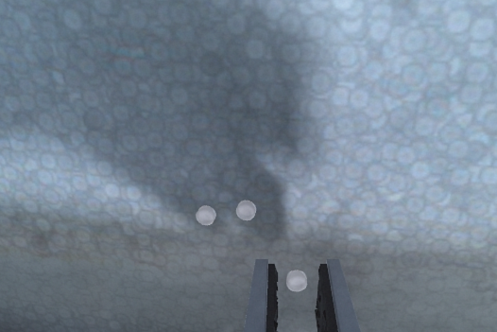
- How far apart are the jaw tips and the point at (206, 236), in cm? Answer in JSON.
- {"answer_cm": 4.8}
- How far do I shift left or right to line up with the point at (68, 330), in cm? Answer in JSON. Use signs: + is right.
- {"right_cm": -11.1}
- In the image seen by the wrist camera, must the arm shift upward or downward to aim at the point at (68, 330)? Answer in JSON.
- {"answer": "down"}
- How far is the point at (68, 330) in front of your fingers, counting only the gripper's forward direction, in cm? Answer in JSON.
- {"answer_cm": 4.7}
